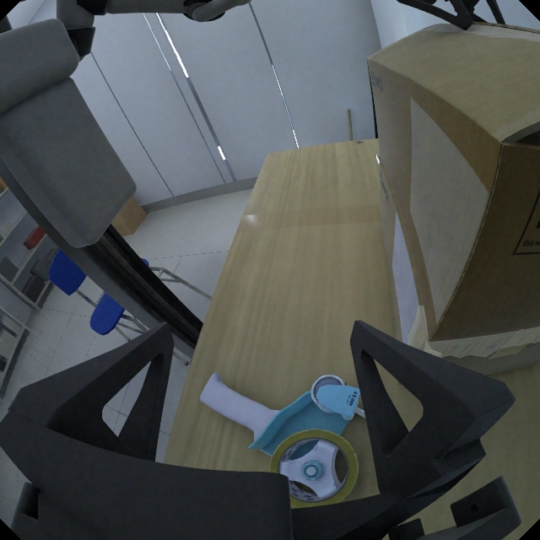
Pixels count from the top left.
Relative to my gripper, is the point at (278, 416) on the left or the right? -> Right
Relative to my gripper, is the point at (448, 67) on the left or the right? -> Right
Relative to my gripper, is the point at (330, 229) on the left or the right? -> Right
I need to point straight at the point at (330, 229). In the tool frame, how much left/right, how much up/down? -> 14.1 cm right, 8.0 cm down
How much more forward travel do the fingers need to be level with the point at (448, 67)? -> 4.9 cm
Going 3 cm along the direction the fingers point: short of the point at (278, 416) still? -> Yes
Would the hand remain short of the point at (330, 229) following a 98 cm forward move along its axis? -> No
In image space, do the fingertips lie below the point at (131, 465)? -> No
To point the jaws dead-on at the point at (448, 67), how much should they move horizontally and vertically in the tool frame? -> 11.7 cm right, 14.9 cm up
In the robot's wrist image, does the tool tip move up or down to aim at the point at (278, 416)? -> Down
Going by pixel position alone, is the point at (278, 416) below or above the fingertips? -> Below
